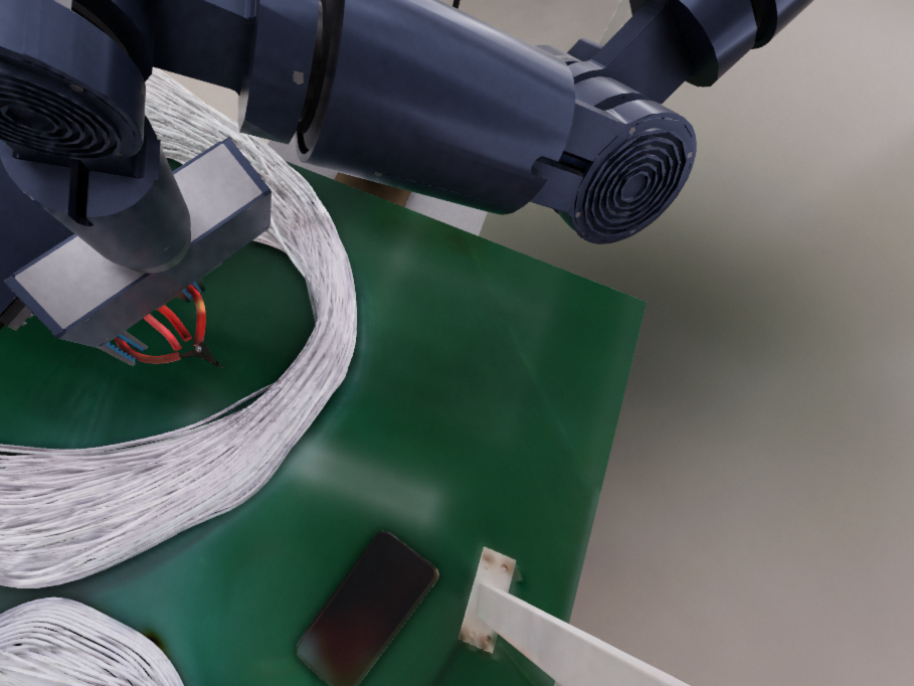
<question>Is it the white post or the black phone that's farther from the camera? Tell me briefly.</question>
<answer>It would be the black phone.</answer>
<question>Looking at the black phone, how wide is it in centimeters? Tell me briefly.</question>
<answer>It measures about 8.0 centimetres.</answer>
<question>Distance, the white post located at [625, 681] to the black phone located at [369, 582] in centimeters? Tell me briefly.</question>
<answer>Somewhere around 31.3 centimetres.</answer>
